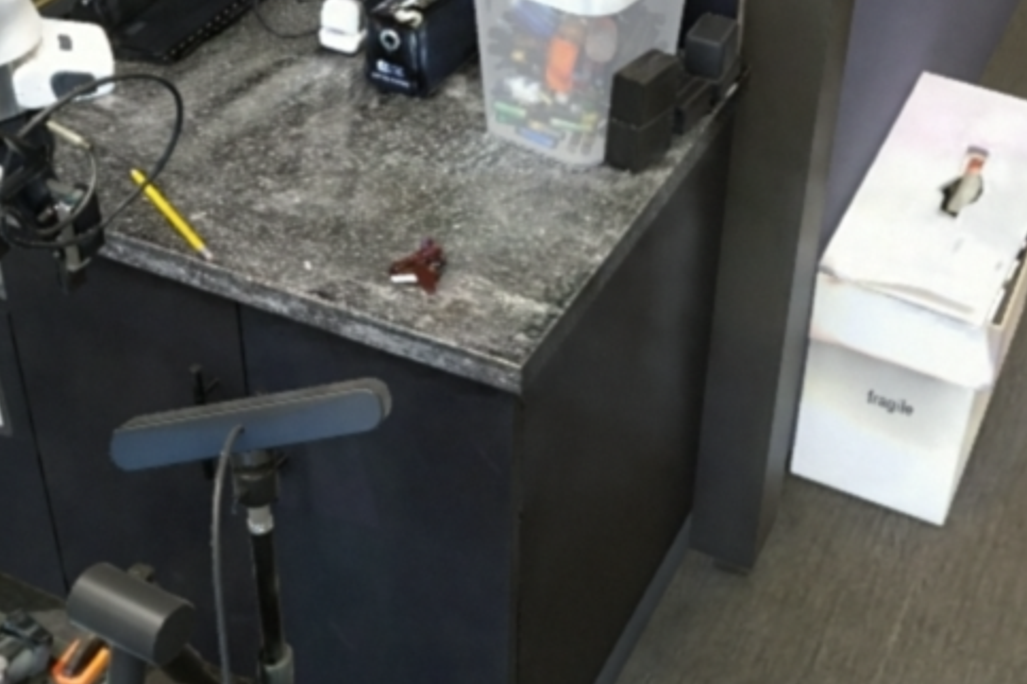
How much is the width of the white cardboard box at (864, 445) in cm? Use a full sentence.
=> From the image, the width of the white cardboard box at (864, 445) is estimated at 27 centimeters.
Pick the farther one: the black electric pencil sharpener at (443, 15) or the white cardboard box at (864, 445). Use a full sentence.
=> Out of the black electric pencil sharpener at (443, 15) and the white cardboard box at (864, 445), the one further from the camera is the white cardboard box.
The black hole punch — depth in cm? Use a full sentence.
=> Looking through the camera, the black hole punch is about 194 centimeters away.
